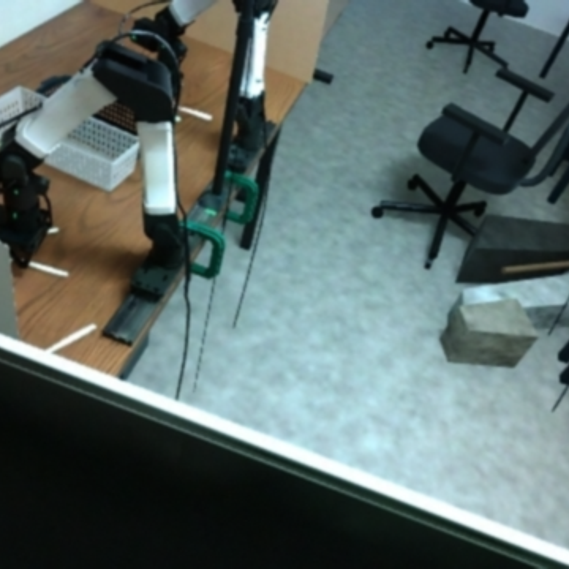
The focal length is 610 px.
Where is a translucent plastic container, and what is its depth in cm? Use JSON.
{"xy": [64, 158], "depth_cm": 137.9}
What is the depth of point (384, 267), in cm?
262.7
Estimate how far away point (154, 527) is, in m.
0.669
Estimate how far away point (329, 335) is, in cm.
227.1
